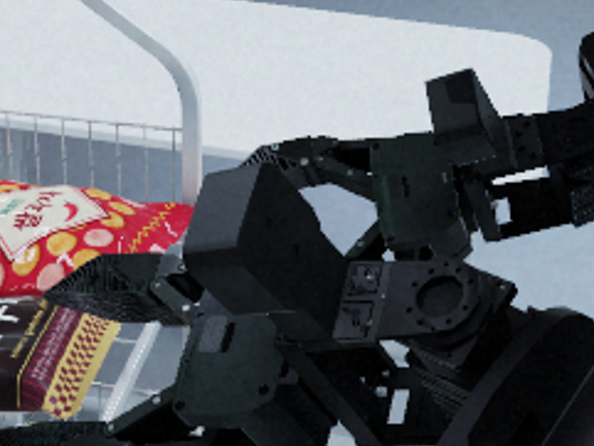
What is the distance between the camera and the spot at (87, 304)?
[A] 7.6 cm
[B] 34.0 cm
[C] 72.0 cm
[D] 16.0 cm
C
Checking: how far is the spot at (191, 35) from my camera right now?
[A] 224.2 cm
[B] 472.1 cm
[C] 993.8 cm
A
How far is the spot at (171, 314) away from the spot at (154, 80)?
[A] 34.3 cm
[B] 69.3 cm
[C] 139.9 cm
C
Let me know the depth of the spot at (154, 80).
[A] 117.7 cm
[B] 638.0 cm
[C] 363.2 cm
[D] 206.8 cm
D
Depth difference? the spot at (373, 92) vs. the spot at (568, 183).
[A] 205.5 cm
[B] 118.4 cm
B
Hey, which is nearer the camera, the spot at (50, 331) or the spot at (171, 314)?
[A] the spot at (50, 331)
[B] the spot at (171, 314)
B
